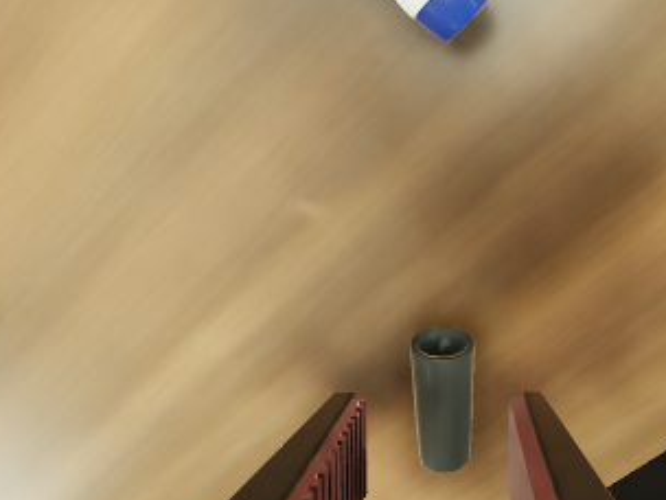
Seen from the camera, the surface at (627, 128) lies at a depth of 4 inches.
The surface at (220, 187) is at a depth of 6 inches.
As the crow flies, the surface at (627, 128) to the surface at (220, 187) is 4 inches.
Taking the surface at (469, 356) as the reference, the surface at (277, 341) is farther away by 1 inch.
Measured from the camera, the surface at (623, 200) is 5 inches away.
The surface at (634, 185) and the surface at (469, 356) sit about 2 inches from each other.
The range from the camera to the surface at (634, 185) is 5 inches.
